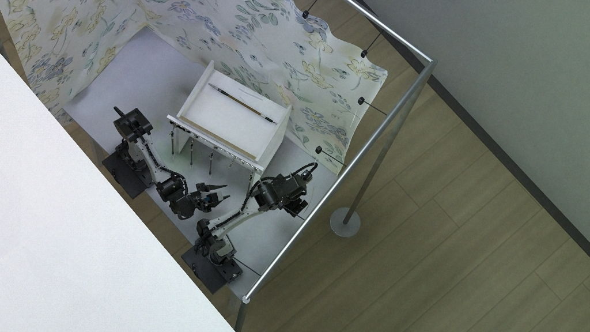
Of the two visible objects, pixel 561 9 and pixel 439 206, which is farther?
pixel 439 206

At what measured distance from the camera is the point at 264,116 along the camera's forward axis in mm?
3599

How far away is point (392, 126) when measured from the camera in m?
4.785

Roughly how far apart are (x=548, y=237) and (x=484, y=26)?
108.5cm

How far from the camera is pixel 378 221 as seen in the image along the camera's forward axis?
15.206 feet

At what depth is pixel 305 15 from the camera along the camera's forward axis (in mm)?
2980

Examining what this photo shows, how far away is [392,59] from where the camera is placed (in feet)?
16.046

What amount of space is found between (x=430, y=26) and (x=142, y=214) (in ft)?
4.944

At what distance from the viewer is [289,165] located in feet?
12.786

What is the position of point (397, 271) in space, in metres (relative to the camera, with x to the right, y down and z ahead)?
(0.451, 0.464, 4.572)

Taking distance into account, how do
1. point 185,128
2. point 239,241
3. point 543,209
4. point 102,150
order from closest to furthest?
1. point 185,128
2. point 239,241
3. point 102,150
4. point 543,209

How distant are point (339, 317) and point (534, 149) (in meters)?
1.121

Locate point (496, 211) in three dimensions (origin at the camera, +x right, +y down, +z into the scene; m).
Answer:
(0.916, 0.208, 4.705)

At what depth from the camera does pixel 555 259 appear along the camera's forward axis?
466.1 centimetres

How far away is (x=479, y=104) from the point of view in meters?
4.648

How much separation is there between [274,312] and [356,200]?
63.0 centimetres

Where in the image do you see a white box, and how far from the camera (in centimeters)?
(239, 135), 357.7 centimeters

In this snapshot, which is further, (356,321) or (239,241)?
(356,321)
